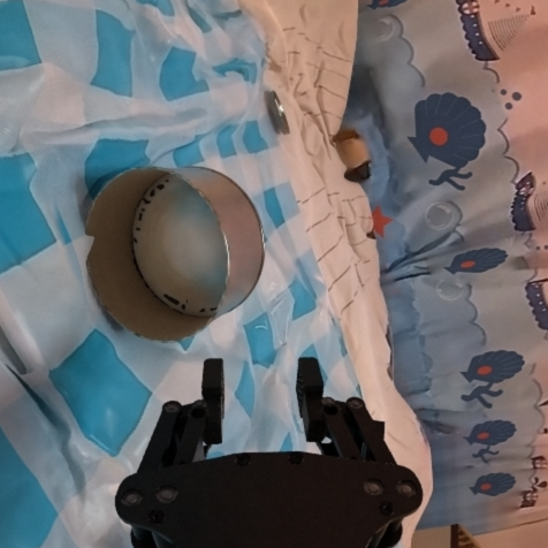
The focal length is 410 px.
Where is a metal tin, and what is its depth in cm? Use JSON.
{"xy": [198, 241], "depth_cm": 26.2}
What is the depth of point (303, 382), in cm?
15.5
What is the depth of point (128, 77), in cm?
28.7
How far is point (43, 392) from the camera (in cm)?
18.4
